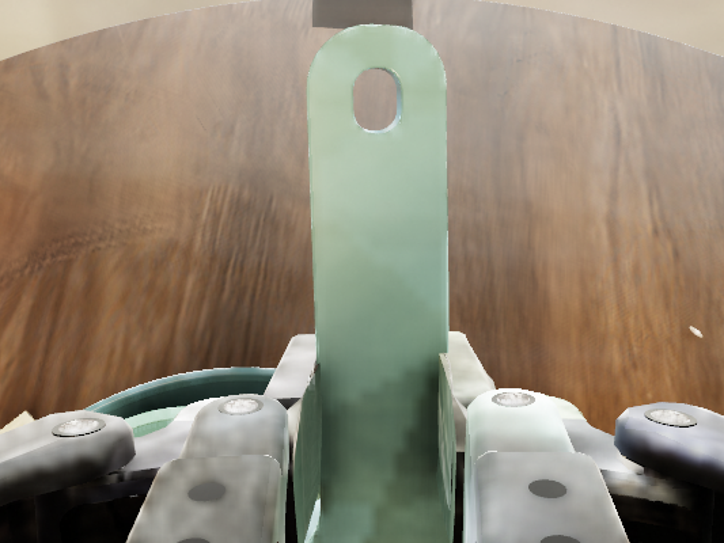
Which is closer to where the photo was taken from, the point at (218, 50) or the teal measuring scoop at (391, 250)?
The teal measuring scoop at (391, 250) is closer to the camera.
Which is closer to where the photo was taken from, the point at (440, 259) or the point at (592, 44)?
The point at (440, 259) is closer to the camera.
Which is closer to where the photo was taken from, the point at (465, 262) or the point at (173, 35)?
The point at (465, 262) is closer to the camera.
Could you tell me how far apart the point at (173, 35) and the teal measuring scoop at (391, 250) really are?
About 28.5 centimeters, straight-line.
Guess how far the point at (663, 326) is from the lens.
I'd say 29.5 centimeters.
